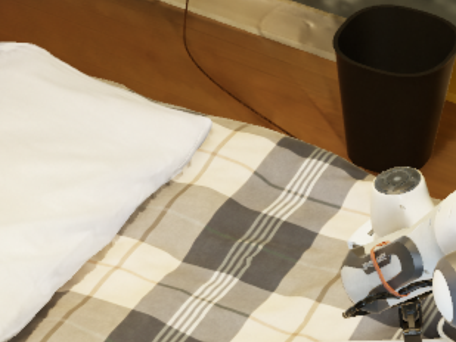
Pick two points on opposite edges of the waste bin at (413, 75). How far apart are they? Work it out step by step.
Actual size ≈ 22.3 cm
Opposite edges: (338, 76), (444, 102)
Apparent size = √((444 - 338)² + (102 - 76)²) = 109 px
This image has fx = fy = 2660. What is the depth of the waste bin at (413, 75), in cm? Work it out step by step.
Distance = focal length × actual size / apparent size = 2660 × 22.3 / 109 = 544.2 cm
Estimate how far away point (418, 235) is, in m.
3.557
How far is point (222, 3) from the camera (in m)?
5.796
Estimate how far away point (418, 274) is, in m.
3.574
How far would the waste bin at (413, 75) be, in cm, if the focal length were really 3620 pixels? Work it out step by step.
Distance = focal length × actual size / apparent size = 3620 × 22.3 / 109 = 740.6 cm
